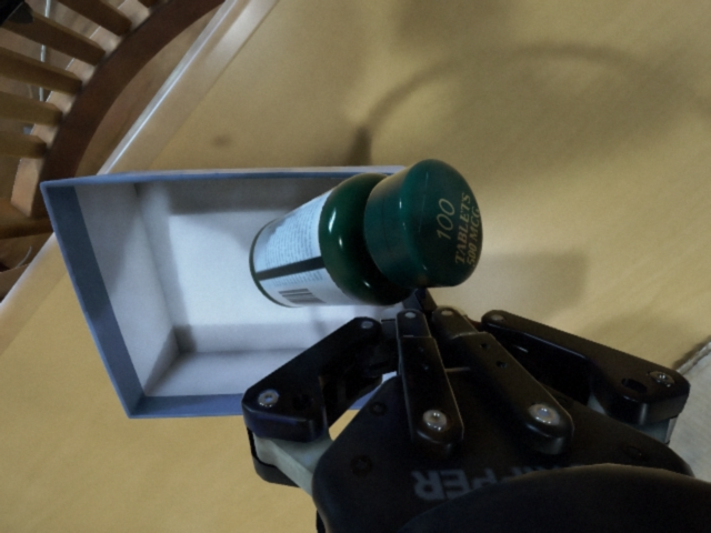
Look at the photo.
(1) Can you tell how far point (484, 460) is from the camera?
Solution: 7 cm
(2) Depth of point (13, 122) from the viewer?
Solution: 86 cm
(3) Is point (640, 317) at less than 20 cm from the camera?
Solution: No
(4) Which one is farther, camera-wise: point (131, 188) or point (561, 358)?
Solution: Point (131, 188)
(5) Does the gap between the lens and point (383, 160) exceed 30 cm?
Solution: No
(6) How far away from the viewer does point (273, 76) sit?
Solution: 19 cm
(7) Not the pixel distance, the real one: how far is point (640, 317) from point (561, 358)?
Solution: 23 cm
